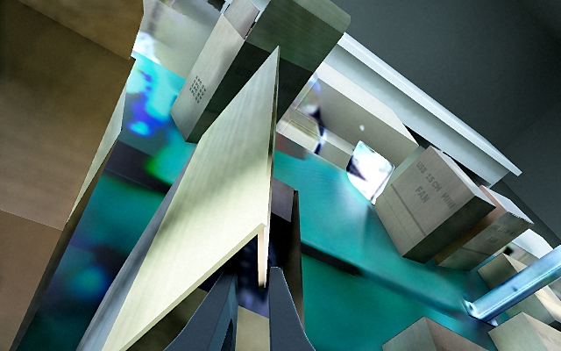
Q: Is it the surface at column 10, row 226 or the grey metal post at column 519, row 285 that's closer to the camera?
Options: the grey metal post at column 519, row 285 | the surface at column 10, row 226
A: the surface at column 10, row 226
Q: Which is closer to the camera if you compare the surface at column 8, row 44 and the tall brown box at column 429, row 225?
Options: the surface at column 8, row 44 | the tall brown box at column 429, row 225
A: the surface at column 8, row 44
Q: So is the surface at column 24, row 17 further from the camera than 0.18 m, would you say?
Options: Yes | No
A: No
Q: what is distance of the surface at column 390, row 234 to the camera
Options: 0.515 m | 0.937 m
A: 0.937 m
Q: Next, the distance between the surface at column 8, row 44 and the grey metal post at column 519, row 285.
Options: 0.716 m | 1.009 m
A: 1.009 m
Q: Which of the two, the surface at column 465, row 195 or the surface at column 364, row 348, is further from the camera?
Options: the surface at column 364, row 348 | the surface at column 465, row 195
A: the surface at column 465, row 195
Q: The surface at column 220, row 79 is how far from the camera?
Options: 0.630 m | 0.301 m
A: 0.630 m
